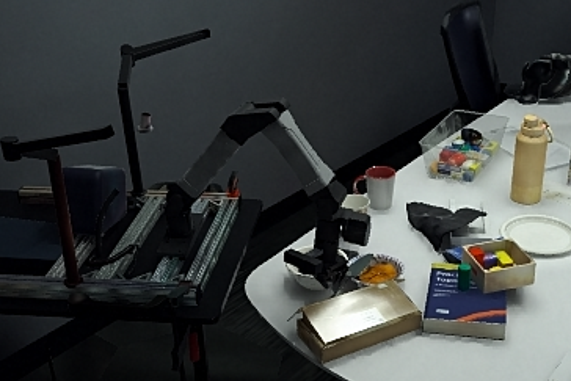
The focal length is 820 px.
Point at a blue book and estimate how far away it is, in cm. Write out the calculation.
Pixel: (485, 309)
Opposite edges: (426, 297), (506, 305)
Size in pixels = √((506 − 426)² + (305 − 297)²) = 80 px
Actual size ≈ 18.4 cm
Distance from the camera = focal length × actual size / size in pixels = 820 × 18.4 / 80 = 188.6 cm
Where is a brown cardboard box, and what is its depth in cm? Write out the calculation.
Pixel: (334, 334)
Opposite edges: (301, 339), (410, 299)
Size in pixels = √((410 − 301)² + (339 − 299)²) = 116 px
Actual size ≈ 26.7 cm
Distance from the camera = focal length × actual size / size in pixels = 820 × 26.7 / 116 = 188.7 cm
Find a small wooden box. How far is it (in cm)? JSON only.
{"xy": [513, 251], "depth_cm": 201.0}
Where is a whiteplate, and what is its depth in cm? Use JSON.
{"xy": [546, 235], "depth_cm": 222.8}
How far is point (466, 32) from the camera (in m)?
3.312
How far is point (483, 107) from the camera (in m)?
3.477
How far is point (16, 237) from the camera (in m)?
2.019
